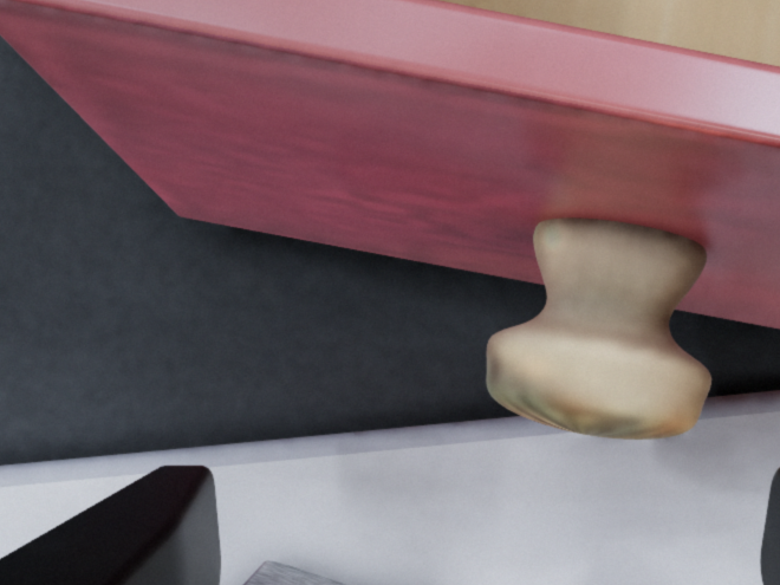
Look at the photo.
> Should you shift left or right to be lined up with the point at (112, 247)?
Left.
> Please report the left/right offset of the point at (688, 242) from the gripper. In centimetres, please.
Right: 2.1 cm.
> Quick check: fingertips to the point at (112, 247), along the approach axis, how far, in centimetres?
8.9 cm.
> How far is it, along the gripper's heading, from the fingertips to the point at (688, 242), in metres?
0.030 m.
